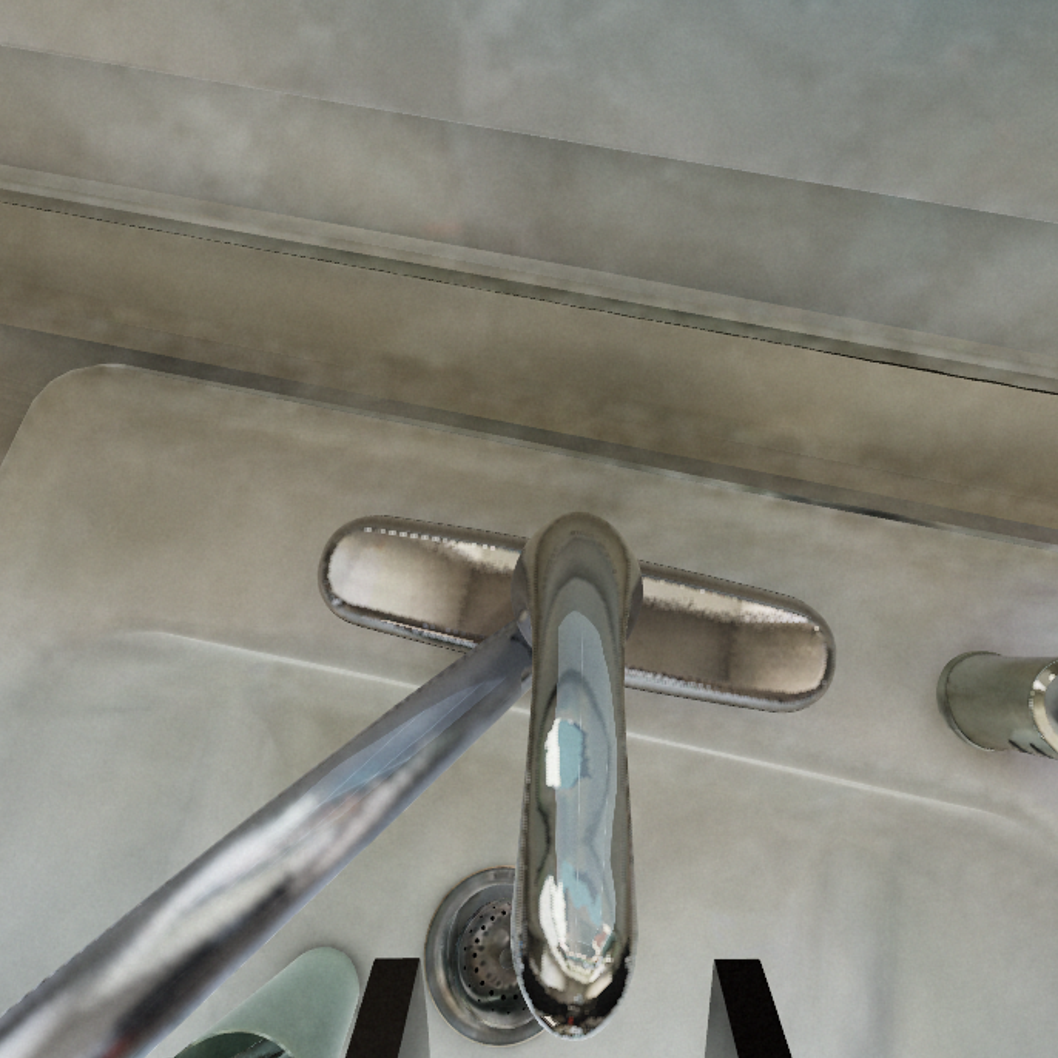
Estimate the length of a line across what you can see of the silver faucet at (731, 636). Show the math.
Physical size ≈ 5.7 cm
Opposite edges: (720, 704), (741, 584)
Size in pixels = sqrt((741 - 720)^2 + (704 - 584)^2) = 122 px
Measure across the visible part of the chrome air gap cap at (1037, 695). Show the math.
Physical size ≈ 4.1 cm
Opposite edges: (1029, 753), (1043, 657)
Size in pixels = sqrt((1043 - 1029)^2 + (753 - 657)^2) = 97 px
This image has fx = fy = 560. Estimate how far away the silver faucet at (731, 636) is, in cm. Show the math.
Distance = focal length * physical size / size in pixels = 560 * 5.7 / 122 = 26.2 cm
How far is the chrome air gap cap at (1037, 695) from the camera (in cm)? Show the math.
Distance = focal length * physical size / size in pixels = 560 * 4.1 / 97 = 23.7 cm
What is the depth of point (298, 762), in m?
0.442
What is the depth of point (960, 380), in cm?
22.7
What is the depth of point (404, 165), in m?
0.198
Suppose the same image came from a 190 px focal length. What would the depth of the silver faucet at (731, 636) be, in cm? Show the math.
Distance = focal length * physical size / size in pixels = 190 * 5.7 / 122 = 8.9 cm
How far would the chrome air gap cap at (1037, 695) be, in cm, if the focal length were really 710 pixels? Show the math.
Distance = focal length * physical size / size in pixels = 710 * 4.1 / 97 = 30.0 cm
